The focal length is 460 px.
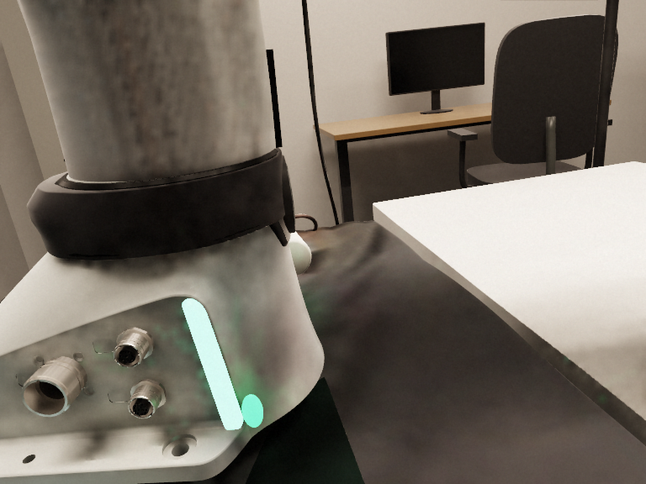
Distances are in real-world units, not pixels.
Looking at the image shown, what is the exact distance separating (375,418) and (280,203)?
139mm

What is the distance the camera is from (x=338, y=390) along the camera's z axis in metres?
0.30

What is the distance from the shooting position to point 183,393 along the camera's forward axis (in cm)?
23.6

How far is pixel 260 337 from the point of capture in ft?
0.81

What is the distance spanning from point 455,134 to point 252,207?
2.07 m

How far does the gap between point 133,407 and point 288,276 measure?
104mm

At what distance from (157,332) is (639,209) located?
0.76 m

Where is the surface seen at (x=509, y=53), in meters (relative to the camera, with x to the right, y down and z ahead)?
(0.712, -0.722, 1.770)

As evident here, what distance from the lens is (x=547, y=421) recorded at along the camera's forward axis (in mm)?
259

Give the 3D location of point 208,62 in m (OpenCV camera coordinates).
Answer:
(-0.051, -0.079, 0.204)

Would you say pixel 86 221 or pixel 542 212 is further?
pixel 542 212

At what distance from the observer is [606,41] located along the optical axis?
1.02 meters

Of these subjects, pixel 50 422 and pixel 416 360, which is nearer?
pixel 50 422

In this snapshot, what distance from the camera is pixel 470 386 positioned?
0.29 meters

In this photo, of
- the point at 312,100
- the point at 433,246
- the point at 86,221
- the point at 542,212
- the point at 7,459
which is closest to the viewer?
the point at 86,221

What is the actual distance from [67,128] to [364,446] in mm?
221

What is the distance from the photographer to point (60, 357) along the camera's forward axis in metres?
0.23

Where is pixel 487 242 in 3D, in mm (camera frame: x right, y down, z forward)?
(232, 1, 654)

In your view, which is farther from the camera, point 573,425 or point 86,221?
point 573,425

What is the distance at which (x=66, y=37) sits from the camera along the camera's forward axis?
0.19 meters

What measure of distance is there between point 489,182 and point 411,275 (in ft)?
5.78

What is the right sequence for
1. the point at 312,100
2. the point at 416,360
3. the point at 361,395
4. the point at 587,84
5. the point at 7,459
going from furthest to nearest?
the point at 587,84, the point at 312,100, the point at 416,360, the point at 361,395, the point at 7,459

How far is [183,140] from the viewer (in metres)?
0.21
